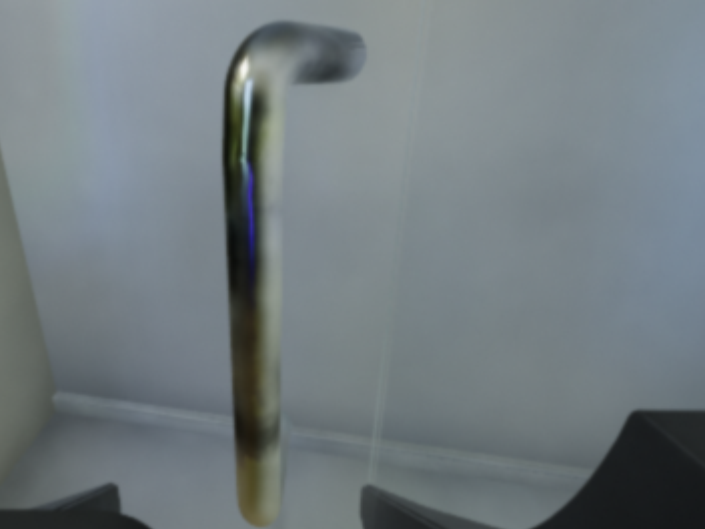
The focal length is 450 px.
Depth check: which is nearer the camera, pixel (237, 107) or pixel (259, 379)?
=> Pixel (237, 107) is closer.
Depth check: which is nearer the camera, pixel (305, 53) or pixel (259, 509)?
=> Pixel (305, 53) is closer.
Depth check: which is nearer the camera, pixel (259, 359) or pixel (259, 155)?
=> Pixel (259, 155) is closer.
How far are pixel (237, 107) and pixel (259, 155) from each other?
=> That's roughly 1.5 cm.
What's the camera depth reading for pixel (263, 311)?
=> Depth: 15.0 cm.
